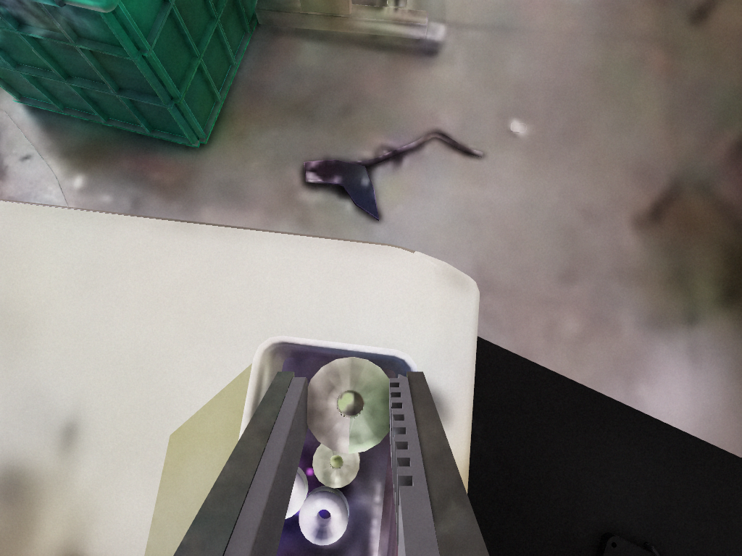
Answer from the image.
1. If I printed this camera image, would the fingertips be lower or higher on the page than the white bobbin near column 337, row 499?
The fingertips are higher in the camera image.
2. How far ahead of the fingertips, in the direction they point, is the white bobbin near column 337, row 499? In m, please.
Still 0.066 m.
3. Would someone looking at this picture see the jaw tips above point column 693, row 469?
Yes.
